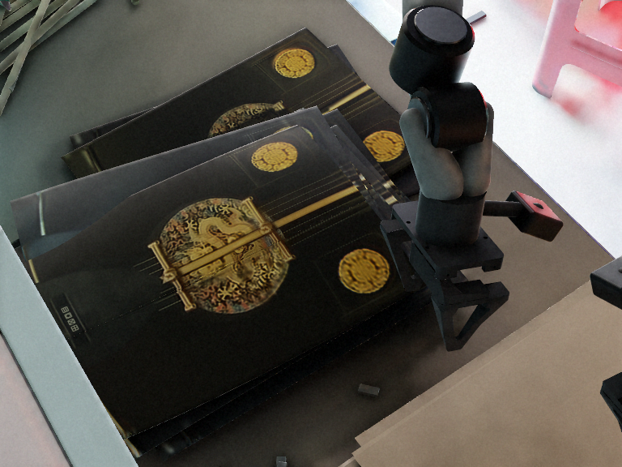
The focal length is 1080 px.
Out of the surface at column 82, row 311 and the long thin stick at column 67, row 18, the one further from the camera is the long thin stick at column 67, row 18.
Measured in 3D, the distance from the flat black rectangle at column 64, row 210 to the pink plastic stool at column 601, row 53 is 140 centimeters.
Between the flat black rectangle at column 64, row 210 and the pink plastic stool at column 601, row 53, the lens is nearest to the flat black rectangle.
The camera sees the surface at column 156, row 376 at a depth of 107 centimeters.
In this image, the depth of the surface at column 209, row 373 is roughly 108 centimeters.
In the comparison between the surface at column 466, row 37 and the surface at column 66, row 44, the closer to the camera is the surface at column 466, row 37.
